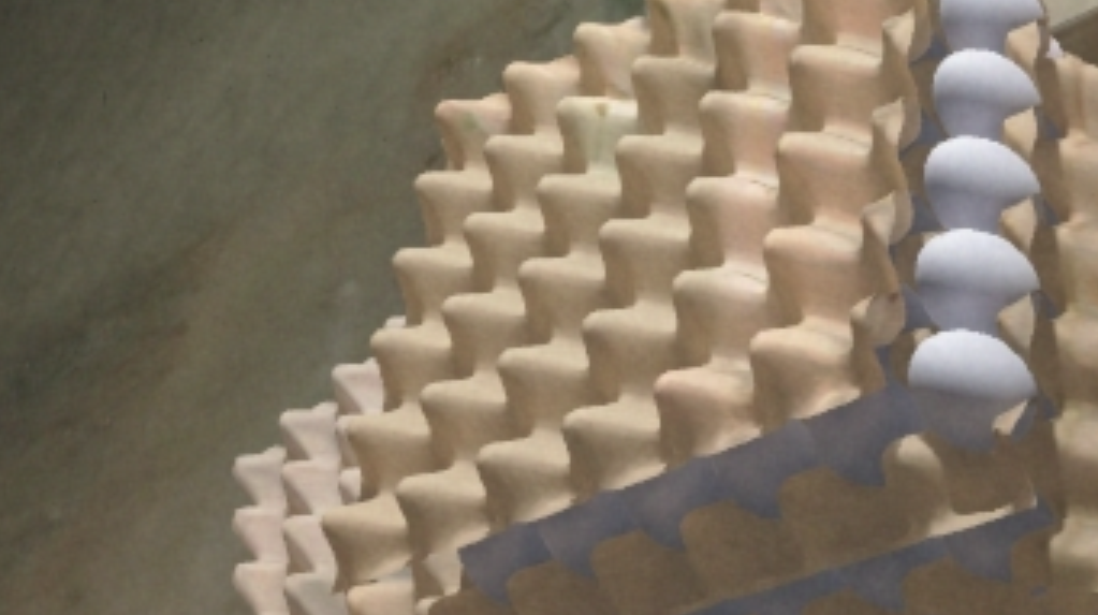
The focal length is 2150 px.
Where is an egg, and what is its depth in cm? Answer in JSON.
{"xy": [980, 375], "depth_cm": 75.6}
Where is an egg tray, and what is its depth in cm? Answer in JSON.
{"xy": [716, 310], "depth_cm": 82.4}
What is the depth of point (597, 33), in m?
0.999
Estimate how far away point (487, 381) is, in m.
0.932
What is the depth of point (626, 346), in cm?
85.2
